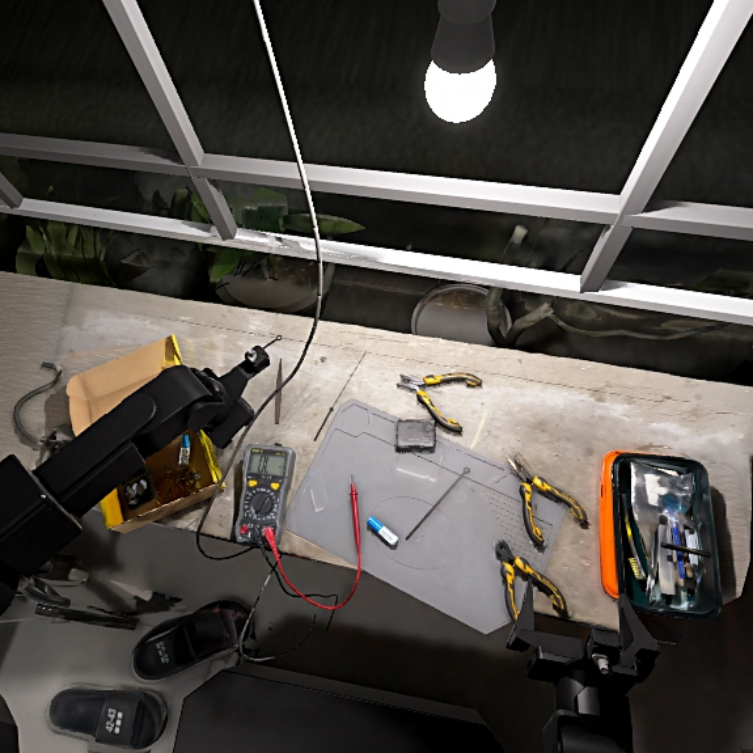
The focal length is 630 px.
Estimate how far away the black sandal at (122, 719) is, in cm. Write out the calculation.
Physical span ≈ 27.7 cm
Opposite edges: (49, 715), (167, 722)
Span in the image = sqrt((167 - 49)^2 + (722 - 715)^2) = 118 px
Distance = focal length * physical span / span in the image = 630 * 27.7 / 118 = 147.9 cm
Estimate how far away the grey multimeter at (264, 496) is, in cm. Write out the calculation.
Physical span ≈ 13.3 cm
Opposite edges: (260, 535), (271, 445)
Span in the image = sqrt((271 - 260)^2 + (535 - 445)^2) = 91 px
Distance = focal length * physical span / span in the image = 630 * 13.3 / 91 = 92.1 cm
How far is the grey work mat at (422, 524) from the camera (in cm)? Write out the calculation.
Physical span ≈ 23.0 cm
Opposite edges: (392, 585), (463, 446)
Span in the image = sqrt((463 - 392)^2 + (585 - 446)^2) = 156 px
Distance = focal length * physical span / span in the image = 630 * 23.0 / 156 = 92.9 cm
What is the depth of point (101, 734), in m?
1.34
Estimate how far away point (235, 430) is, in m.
0.85
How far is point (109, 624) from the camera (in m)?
1.43
